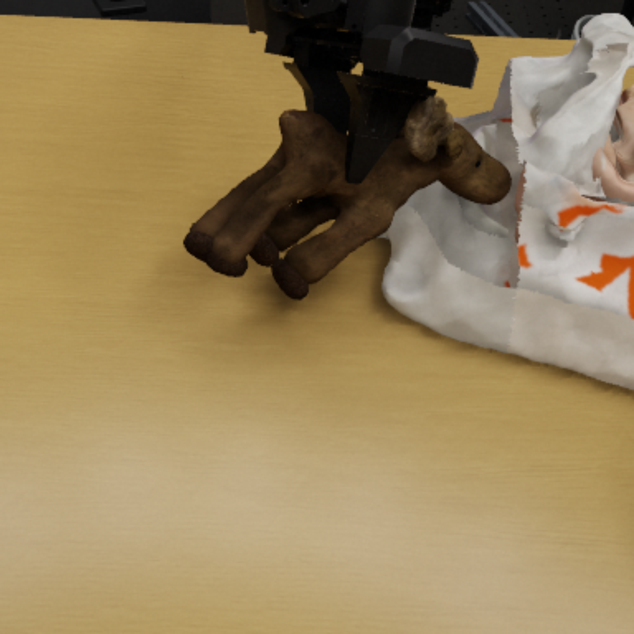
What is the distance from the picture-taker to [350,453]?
23.06 inches

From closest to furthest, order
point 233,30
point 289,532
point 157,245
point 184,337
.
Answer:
point 289,532 → point 184,337 → point 157,245 → point 233,30

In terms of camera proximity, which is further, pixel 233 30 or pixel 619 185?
pixel 233 30

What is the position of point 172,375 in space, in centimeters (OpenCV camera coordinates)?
(-9.2, 3.7, 61.9)

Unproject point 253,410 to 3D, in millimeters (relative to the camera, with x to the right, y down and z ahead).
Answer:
(-40, 57, 603)

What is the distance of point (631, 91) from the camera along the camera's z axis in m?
0.831

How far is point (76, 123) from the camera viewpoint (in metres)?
0.830

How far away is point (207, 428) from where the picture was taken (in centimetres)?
58.9

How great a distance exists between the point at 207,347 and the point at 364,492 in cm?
14.8

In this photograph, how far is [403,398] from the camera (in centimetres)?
62.2

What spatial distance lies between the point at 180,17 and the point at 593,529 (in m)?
1.881

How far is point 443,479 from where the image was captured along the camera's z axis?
578 millimetres

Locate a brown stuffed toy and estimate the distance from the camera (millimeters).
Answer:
[311,154], 622 millimeters

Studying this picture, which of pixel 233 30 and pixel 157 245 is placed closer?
pixel 157 245

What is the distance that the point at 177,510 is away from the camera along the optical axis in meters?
0.543

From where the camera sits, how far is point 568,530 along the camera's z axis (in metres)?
0.559

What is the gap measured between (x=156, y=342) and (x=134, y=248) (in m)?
0.101

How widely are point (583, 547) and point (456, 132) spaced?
271mm
